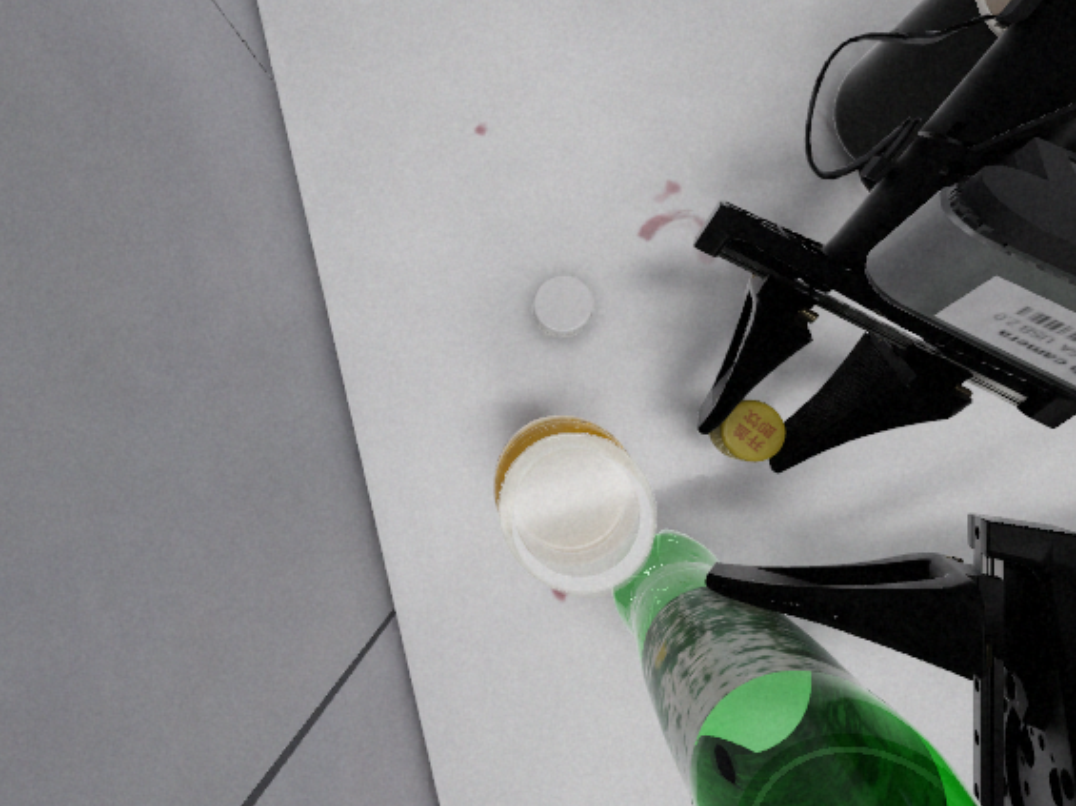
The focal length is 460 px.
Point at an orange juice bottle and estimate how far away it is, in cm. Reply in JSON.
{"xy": [549, 481], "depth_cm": 12.3}
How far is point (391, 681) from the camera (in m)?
0.27
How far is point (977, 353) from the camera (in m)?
0.16
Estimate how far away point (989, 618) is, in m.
0.13
